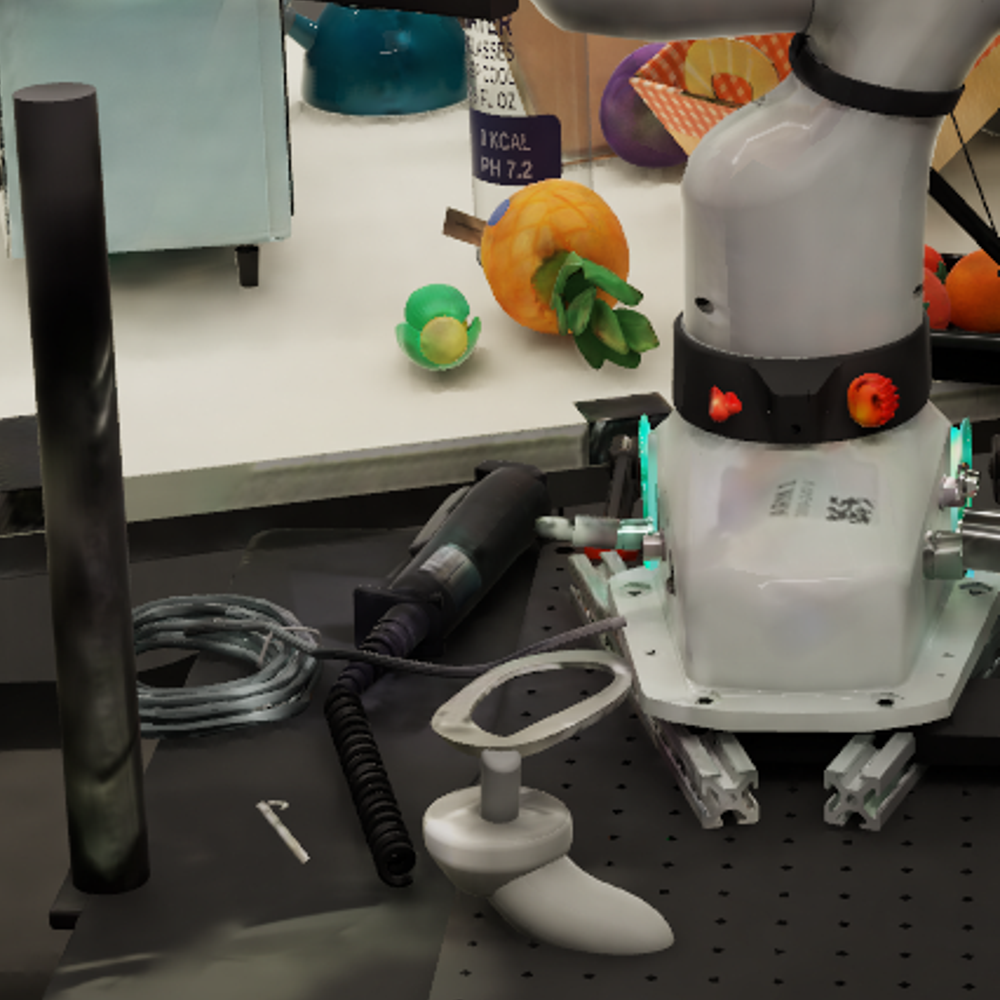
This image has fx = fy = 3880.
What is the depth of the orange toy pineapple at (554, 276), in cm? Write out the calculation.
Actual size ~ 8.3 cm
Opposite edges: (508, 314), (621, 223)
Size in pixels = sqrt((621 - 508)**2 + (314 - 223)**2) = 145 px
Depth = focal length * actual size / size in pixels = 3880 * 8.3 / 145 = 222.1 cm
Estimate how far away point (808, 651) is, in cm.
172.0
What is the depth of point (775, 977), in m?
1.575
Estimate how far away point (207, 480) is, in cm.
207.8
